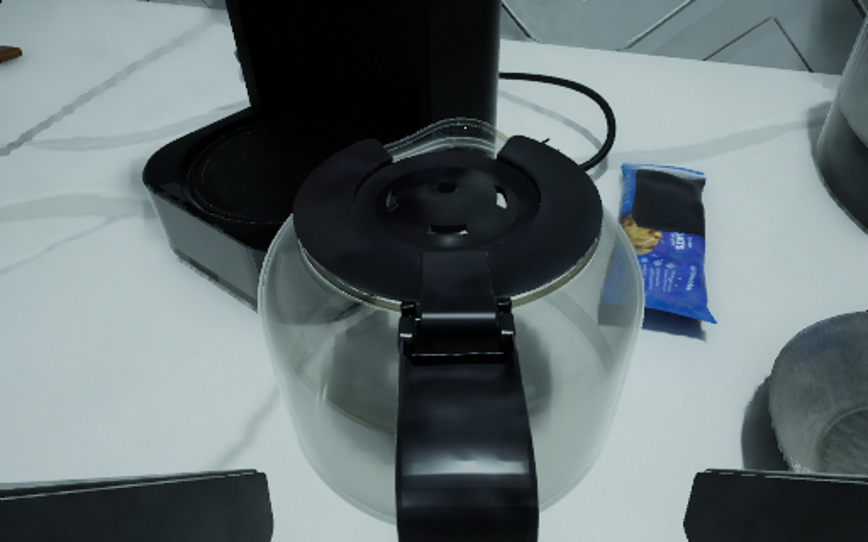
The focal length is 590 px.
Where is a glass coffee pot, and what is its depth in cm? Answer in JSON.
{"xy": [434, 315], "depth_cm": 13.4}
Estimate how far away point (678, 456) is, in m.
0.222
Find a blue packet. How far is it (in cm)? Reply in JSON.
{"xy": [662, 249], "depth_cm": 29.6}
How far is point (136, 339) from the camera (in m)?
0.274
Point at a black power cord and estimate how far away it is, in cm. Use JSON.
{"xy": [543, 77], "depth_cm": 41.9}
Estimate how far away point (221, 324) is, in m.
0.281
